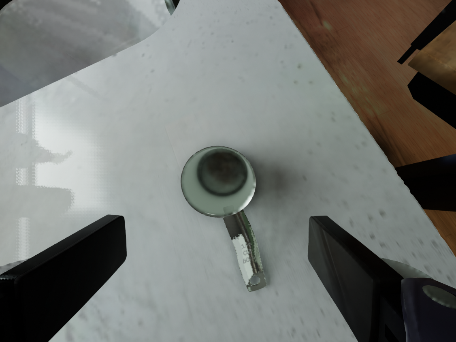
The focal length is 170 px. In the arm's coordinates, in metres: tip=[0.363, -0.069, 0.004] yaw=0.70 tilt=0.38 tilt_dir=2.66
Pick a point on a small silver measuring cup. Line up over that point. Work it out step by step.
Small silver measuring cup: pixel (227, 171)
Spot straight below the gripper: (235, 217)
Error right in the picture ≈ -0.010 m
Error up in the picture ≈ 0.039 m
Picture right, in the arm's axes = (cos(yaw), sin(yaw)) = (cos(0.70), sin(0.70)) = (0.765, 0.644)
Picture up, in the arm's axes = (-sin(yaw), cos(yaw)) = (-0.644, 0.765)
Move = error right × picture right + error up × picture up = -0.010 × (0.765, 0.644) + 0.039 × (-0.644, 0.765) = (-0.033, 0.023) m
Target = tip + move = (0.363, -0.069) + (-0.033, 0.023) = (0.330, -0.046) m
Length of the move = √((-0.033)² + 0.023²) = 0.040 m
Already lined up (within 0.02 m)? 0.040 ≥ 0.02, so no
